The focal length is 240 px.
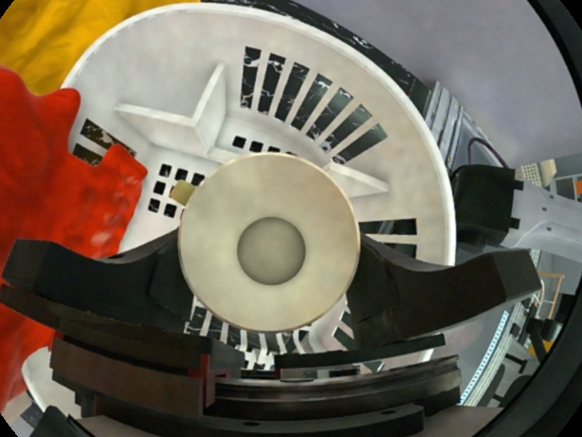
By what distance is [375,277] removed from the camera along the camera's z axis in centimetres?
9.4

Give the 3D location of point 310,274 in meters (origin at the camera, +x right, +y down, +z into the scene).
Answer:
(0.014, 0.040, 0.169)

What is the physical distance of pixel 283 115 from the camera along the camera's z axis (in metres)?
0.30

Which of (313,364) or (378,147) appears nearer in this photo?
(313,364)

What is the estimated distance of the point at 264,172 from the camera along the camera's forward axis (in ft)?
0.42

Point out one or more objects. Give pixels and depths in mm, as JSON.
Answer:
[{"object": "white plastic basket", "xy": [153, 56], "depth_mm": 154}]

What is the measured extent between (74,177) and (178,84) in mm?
144

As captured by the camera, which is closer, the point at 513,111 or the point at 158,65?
the point at 158,65

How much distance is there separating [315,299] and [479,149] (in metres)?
0.51

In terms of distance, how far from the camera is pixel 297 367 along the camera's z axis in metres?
0.07

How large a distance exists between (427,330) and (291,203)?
0.13m

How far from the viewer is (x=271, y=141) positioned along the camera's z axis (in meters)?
0.29

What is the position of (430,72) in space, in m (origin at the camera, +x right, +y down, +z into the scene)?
(0.286, -0.295, 0.367)

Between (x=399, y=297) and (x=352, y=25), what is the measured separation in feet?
1.69

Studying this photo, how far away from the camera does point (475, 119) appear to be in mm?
392

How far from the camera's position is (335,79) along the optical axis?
17.1 cm

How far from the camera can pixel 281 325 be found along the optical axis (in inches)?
4.03
